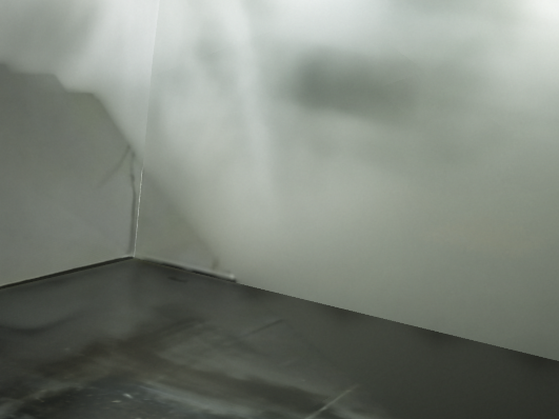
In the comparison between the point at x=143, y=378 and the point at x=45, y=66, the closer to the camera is the point at x=143, y=378.
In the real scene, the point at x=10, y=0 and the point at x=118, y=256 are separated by 0.5 metres, point to point.
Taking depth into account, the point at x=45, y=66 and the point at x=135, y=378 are 0.5 metres apart.
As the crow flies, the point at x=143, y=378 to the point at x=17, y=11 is 0.6 metres.
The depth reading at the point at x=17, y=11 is 1.4 metres.
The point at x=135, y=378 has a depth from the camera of 1.2 metres.
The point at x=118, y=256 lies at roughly 1.8 metres from the camera.
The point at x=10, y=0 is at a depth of 1.4 metres.
